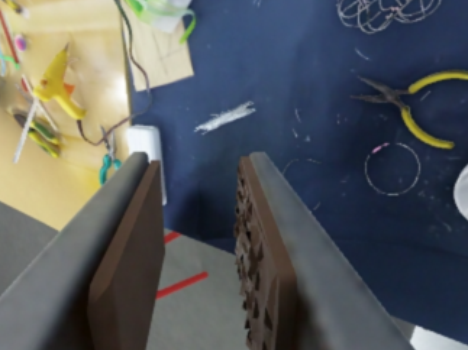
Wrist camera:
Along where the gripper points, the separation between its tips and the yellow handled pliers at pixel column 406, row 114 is 321mm.
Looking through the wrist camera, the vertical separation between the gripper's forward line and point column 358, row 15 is 68mm up.
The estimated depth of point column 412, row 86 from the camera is 390mm.
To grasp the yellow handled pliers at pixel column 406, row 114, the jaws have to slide right.
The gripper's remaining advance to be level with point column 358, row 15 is 365mm.
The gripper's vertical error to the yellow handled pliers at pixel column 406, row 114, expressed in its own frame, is 34mm down.
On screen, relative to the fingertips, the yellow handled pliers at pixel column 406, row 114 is higher.
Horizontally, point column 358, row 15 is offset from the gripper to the right.
